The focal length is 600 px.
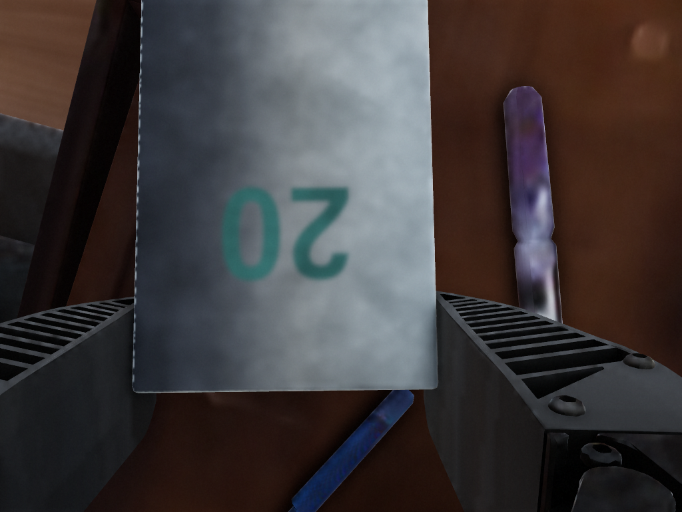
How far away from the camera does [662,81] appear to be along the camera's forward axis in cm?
22.2

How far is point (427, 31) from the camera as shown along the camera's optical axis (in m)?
0.117

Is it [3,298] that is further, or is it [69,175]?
[3,298]

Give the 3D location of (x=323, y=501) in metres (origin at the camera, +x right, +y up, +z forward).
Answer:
(-0.006, -0.081, 0.199)

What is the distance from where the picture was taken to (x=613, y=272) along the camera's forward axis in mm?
215

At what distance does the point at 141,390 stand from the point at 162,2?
7.4 centimetres

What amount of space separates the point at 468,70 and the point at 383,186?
0.128m

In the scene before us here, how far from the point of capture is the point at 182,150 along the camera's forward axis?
11.4cm

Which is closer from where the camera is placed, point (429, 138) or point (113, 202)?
point (429, 138)

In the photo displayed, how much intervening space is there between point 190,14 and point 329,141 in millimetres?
37

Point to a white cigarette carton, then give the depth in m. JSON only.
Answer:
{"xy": [256, 296], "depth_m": 0.111}

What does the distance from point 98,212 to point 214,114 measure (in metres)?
0.119

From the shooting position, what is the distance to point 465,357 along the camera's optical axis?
0.305ft

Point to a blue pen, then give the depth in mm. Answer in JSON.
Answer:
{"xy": [393, 403], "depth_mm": 202}

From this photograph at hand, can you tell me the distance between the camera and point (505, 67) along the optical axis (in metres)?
0.222

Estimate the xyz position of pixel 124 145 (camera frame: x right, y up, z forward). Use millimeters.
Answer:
(-79, 40, 218)

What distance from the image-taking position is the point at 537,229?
0.663 ft

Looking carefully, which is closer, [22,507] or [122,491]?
[22,507]

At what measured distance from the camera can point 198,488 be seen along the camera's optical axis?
20.7 cm
